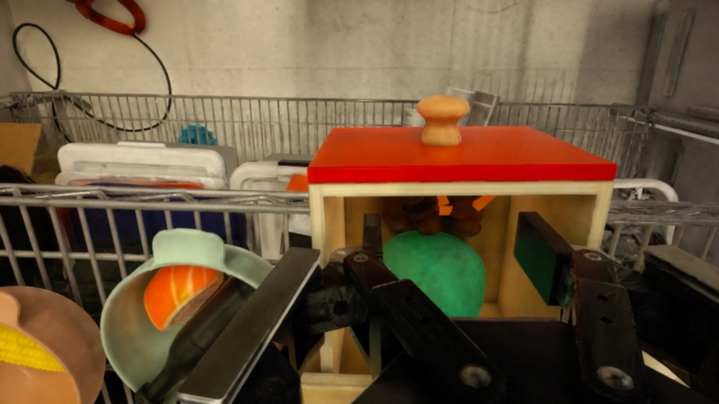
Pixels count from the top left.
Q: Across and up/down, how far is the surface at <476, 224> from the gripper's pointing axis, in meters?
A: To line the gripper up with the surface at <476, 224> in its own frame, it should move 0.021 m to the right and 0.011 m down.
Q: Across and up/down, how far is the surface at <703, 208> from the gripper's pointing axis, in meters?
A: The alignment correction needed for the surface at <703, 208> in the gripper's own frame is 0.192 m to the right and 0.026 m down.
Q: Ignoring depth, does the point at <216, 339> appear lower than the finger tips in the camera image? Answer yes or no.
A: Yes.
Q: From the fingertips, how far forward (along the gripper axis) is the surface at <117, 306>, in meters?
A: Roughly 0.032 m ahead of the tips.
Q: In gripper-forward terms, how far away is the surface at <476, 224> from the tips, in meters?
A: 0.028 m along the approach axis.
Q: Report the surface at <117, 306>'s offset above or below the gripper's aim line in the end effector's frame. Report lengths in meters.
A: Roughly 0.070 m down.
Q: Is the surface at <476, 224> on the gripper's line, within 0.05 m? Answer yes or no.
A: Yes
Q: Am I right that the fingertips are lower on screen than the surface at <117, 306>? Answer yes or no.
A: No.
